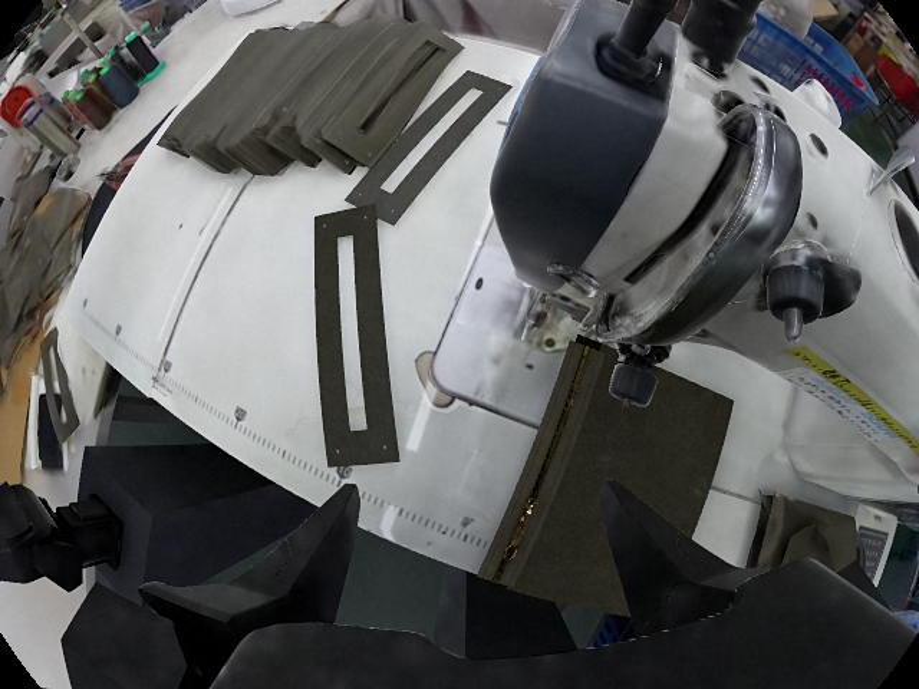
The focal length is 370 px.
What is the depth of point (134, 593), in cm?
22.6
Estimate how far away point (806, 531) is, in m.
0.19
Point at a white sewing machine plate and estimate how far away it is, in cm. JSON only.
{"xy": [506, 300], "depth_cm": 27.4}
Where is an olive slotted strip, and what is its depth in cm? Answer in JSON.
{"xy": [345, 452], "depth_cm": 25.4}
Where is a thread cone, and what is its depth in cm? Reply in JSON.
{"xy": [147, 58], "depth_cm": 42.3}
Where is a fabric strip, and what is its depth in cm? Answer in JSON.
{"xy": [49, 346], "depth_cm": 32.6}
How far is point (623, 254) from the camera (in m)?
0.10
